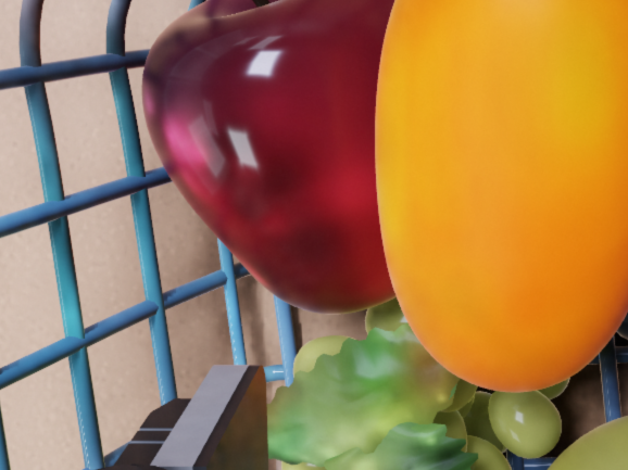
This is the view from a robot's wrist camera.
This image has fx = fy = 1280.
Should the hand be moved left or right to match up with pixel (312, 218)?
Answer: Left.
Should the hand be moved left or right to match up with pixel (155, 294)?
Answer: Left.
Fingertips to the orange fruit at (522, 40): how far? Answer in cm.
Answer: 7 centimetres.
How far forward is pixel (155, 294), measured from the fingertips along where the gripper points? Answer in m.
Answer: 0.12 metres.
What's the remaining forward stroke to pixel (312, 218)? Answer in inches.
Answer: 4 inches.
